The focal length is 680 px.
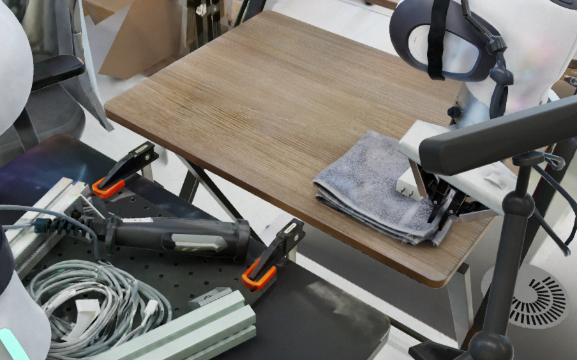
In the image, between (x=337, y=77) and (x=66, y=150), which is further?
(x=337, y=77)

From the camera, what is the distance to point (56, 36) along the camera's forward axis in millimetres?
1533

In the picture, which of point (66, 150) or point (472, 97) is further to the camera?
point (66, 150)

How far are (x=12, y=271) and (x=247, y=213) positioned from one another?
1.358 meters

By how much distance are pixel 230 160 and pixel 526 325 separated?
1006mm

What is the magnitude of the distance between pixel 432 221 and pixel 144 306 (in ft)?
1.230

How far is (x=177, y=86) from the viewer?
46.15 inches

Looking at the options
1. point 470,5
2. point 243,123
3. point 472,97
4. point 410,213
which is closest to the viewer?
point 470,5

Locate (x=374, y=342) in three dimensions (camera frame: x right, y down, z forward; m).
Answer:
(0.096, 0.183, 0.771)

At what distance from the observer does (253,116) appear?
1.106 m

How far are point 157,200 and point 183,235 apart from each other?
0.152 m

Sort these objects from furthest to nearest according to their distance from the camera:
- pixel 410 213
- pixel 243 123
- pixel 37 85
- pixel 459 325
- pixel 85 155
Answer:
pixel 37 85 > pixel 459 325 > pixel 243 123 > pixel 85 155 > pixel 410 213

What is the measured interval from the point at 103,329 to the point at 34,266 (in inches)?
5.45

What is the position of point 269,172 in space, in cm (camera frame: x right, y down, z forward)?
(-2.8, -1.0, 99.9)

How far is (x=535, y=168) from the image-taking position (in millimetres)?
654

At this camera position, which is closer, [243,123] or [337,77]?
[243,123]

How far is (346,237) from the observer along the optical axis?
905 mm

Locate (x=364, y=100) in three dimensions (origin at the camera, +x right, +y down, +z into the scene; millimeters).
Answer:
(127, -134, 1148)

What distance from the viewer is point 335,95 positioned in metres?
1.157

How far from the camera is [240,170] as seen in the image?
1.003 meters

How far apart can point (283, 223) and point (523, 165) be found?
1.385 metres

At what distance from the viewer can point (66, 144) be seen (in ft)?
3.386

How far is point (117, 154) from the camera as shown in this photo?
7.070ft
